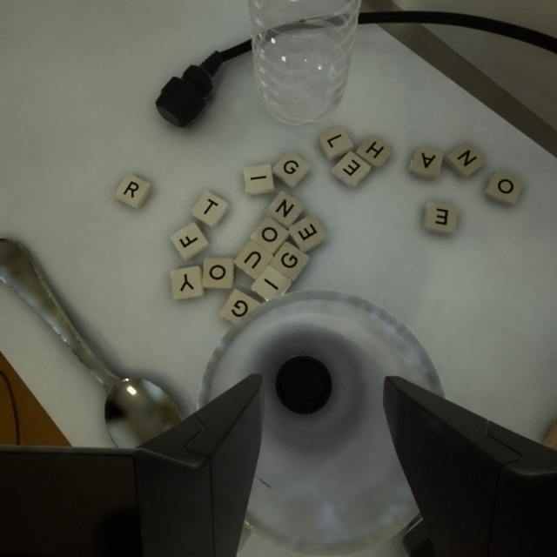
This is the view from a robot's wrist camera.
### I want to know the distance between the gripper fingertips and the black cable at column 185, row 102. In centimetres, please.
21.4

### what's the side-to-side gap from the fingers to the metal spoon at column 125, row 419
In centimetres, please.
left 10.9

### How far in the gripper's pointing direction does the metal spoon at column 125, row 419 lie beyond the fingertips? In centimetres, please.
8.2

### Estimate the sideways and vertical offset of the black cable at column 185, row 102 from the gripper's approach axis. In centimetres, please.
left 8.3 and up 12.9

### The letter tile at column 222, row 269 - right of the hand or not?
no

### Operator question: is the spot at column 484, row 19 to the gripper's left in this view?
no

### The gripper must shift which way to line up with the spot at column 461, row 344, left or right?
right

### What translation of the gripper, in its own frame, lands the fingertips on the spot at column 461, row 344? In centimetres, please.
right 9.4, down 2.4 and forward 10.4

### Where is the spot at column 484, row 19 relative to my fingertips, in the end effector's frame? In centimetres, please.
right 10.8, up 17.4 and forward 14.5

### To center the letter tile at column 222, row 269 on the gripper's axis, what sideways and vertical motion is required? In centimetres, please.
left 5.5 and up 2.0

